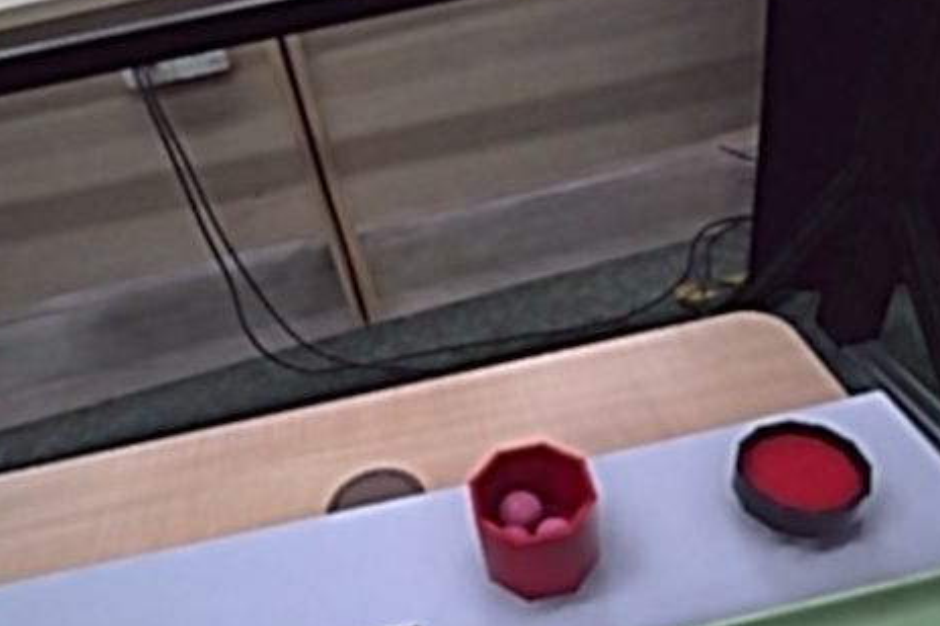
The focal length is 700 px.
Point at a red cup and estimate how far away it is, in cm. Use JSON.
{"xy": [533, 560], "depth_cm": 26.0}
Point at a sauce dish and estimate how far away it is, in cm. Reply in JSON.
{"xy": [807, 487], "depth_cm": 28.2}
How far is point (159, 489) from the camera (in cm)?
38.7
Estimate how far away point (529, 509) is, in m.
0.289
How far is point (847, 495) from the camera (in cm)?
27.7
